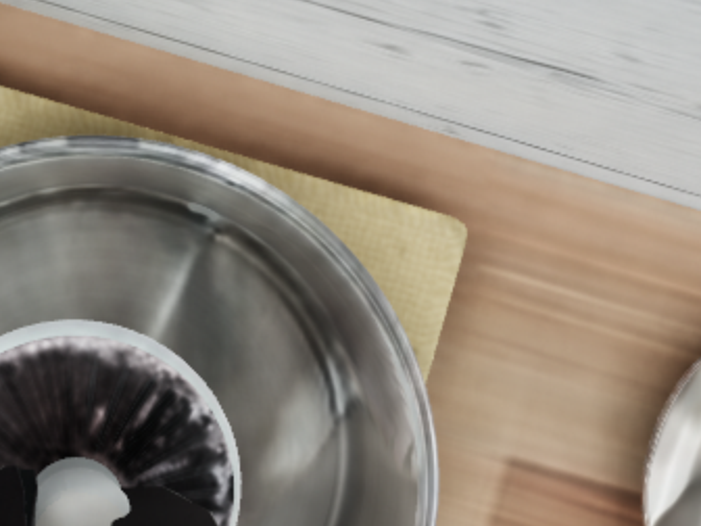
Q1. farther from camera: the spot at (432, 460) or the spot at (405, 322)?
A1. The spot at (405, 322)

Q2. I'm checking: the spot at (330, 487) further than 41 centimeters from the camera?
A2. No

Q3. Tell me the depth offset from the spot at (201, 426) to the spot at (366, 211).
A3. Approx. 5.0 centimeters

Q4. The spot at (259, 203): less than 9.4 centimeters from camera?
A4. No

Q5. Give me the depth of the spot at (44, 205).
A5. Approx. 20.7 centimeters

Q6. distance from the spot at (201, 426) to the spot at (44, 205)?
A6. Approx. 5.9 centimeters

